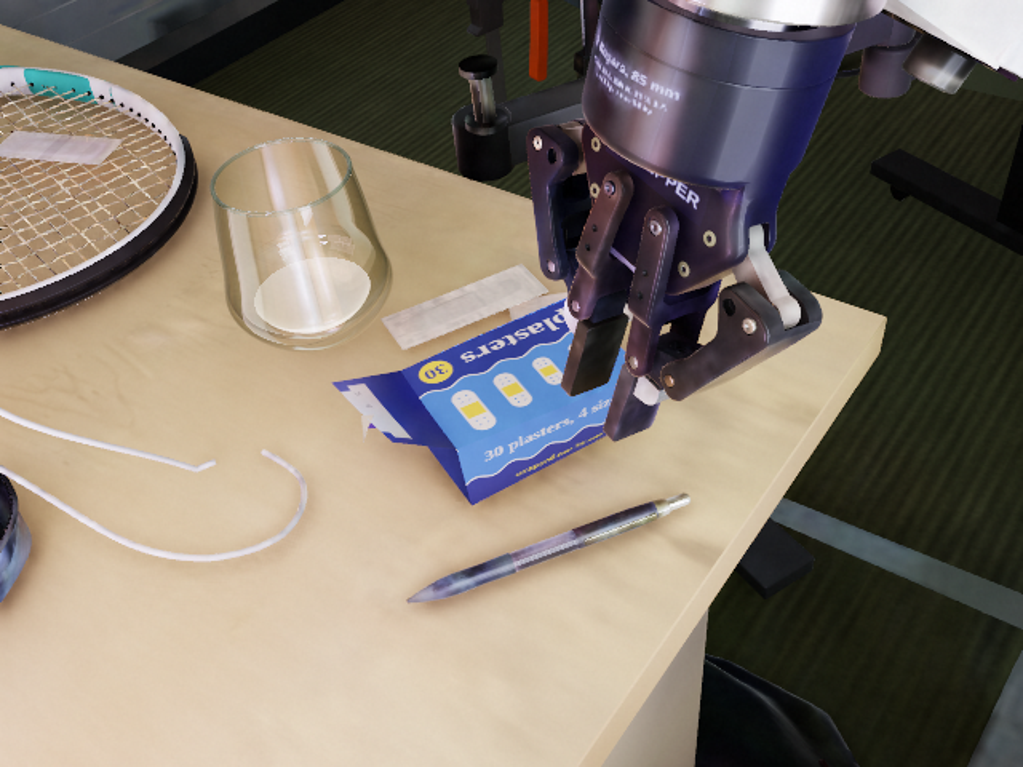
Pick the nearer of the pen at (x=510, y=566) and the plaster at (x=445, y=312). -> pen
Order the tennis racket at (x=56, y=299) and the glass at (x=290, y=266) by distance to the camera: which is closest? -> glass
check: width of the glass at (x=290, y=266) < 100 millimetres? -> Yes.
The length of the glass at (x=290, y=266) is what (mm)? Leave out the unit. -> 121
